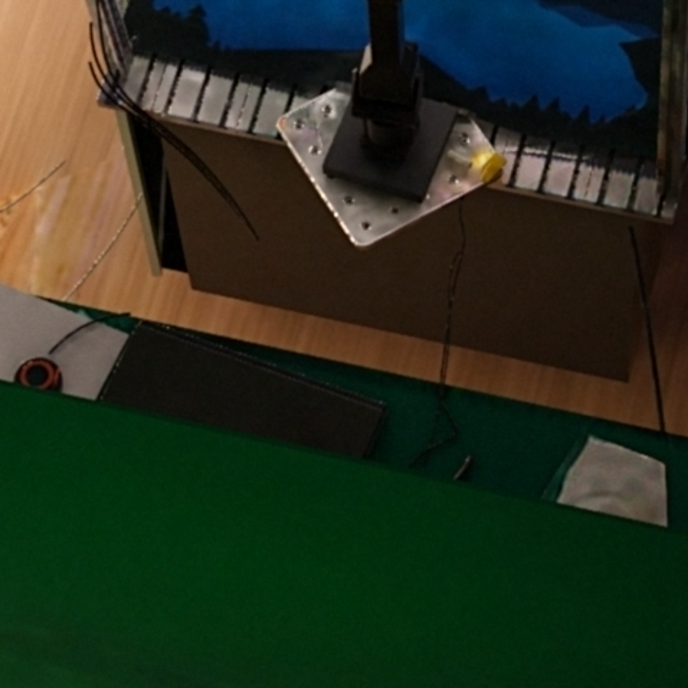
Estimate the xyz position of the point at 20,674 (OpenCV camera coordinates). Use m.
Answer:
(-0.356, 0.364, 3.810)

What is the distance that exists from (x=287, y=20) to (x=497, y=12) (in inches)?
11.25

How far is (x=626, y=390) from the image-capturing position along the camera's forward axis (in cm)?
526.2

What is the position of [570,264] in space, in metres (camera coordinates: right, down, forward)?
(0.318, -0.112, 4.859)

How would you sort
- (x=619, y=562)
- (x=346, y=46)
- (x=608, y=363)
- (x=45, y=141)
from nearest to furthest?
(x=619, y=562) → (x=346, y=46) → (x=608, y=363) → (x=45, y=141)

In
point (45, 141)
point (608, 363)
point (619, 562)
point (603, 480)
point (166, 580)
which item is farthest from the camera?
point (45, 141)

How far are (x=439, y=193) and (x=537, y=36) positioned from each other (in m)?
0.277

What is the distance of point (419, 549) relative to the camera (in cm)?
317.3

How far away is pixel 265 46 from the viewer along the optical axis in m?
4.687

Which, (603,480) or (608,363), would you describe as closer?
(603,480)

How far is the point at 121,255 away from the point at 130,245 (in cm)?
2.2

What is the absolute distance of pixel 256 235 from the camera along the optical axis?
192.49 inches

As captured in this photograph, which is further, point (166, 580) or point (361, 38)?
point (361, 38)

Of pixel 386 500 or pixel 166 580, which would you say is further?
pixel 166 580

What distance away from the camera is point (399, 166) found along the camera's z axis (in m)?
4.551

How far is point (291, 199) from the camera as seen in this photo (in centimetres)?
490.5

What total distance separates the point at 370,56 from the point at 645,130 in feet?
1.370

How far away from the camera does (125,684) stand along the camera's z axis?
12.289 feet

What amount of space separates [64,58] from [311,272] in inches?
28.14

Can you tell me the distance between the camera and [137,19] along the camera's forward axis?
471.0 cm

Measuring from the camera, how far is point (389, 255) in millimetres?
4984

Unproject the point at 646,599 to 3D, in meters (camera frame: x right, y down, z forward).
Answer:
(0.274, 0.231, 3.138)

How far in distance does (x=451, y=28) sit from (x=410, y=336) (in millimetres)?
670
